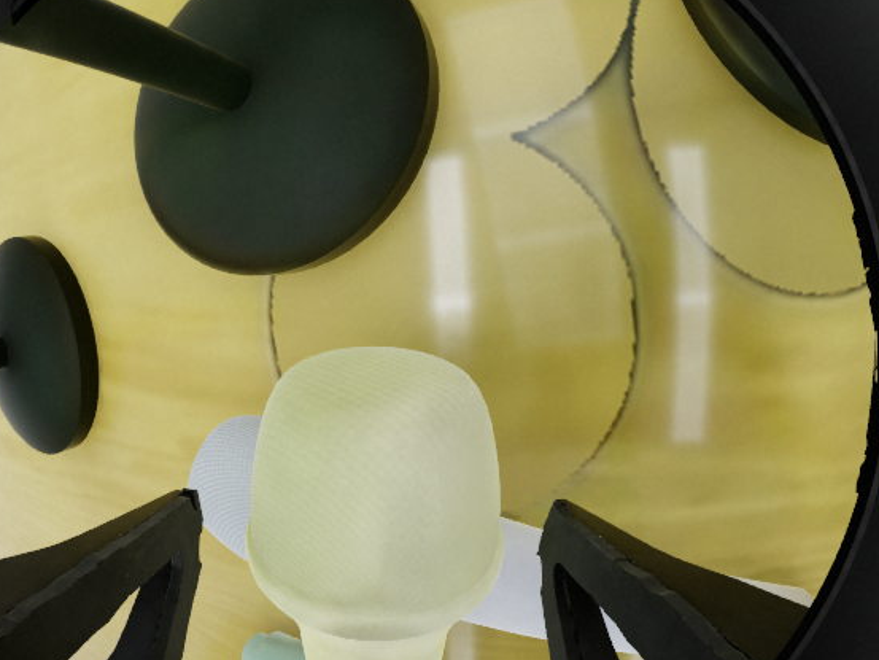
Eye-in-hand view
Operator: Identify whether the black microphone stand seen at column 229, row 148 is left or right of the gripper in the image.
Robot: left
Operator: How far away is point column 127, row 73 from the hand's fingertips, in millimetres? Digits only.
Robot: 113
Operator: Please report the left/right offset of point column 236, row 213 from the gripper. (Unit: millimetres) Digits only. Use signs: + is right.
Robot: -42
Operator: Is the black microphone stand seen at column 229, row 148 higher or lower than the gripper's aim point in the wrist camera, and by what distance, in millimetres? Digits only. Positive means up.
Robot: 73
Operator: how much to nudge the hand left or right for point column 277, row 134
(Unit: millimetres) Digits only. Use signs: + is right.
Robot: -28
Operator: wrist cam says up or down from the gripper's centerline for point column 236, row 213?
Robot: up
